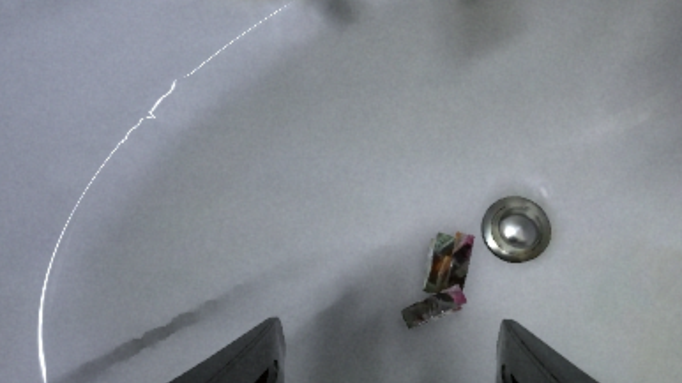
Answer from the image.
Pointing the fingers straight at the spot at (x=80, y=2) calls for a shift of 18 cm to the left and 10 cm up.
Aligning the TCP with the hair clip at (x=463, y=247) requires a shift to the right.
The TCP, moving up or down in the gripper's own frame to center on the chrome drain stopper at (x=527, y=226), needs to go 5 cm down.
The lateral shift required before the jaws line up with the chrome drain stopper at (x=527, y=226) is 12 cm to the right.
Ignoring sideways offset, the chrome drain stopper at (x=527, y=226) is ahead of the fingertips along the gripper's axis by 19 cm.
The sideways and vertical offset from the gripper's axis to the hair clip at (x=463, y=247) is 6 cm to the right and 7 cm down.
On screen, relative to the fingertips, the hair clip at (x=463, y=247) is higher.
